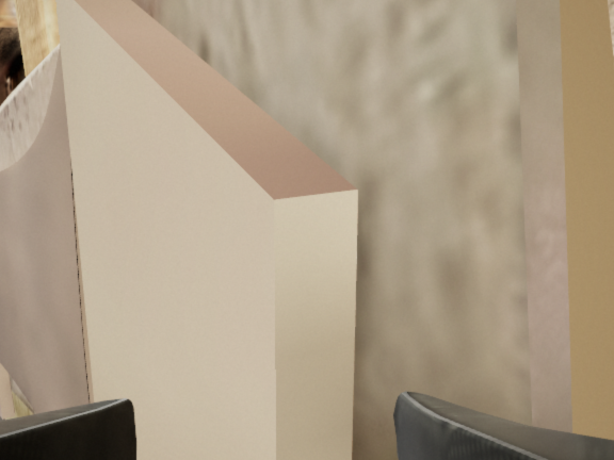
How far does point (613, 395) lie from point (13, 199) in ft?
0.95

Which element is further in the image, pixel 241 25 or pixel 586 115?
pixel 241 25

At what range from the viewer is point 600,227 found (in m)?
0.11

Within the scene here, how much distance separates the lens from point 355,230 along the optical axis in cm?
11.2

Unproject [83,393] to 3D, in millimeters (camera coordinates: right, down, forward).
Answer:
(-88, 65, 254)

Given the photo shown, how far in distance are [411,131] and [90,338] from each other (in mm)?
139

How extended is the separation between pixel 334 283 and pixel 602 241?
0.148 ft

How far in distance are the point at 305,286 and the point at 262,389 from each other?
0.02 meters

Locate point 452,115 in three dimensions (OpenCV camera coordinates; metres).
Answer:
(0.021, -0.016, 0.093)

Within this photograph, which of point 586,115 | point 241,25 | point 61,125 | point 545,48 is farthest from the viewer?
point 61,125

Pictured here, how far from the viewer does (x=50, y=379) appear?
0.993 feet

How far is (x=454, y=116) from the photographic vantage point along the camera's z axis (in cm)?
9.2

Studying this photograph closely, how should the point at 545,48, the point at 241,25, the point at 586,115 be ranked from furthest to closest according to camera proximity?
the point at 241,25, the point at 586,115, the point at 545,48

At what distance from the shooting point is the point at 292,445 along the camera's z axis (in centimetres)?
11.3

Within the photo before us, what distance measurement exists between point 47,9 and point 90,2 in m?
0.23

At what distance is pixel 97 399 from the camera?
20.2 cm

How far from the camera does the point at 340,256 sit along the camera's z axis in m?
0.11

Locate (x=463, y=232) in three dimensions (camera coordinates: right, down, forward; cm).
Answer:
(2.3, 0.0, 9.4)

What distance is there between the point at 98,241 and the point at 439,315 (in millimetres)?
111

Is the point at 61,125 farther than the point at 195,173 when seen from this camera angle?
Yes

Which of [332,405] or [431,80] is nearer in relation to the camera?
[431,80]

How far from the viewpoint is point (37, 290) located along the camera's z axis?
299 millimetres

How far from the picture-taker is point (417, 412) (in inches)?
3.31
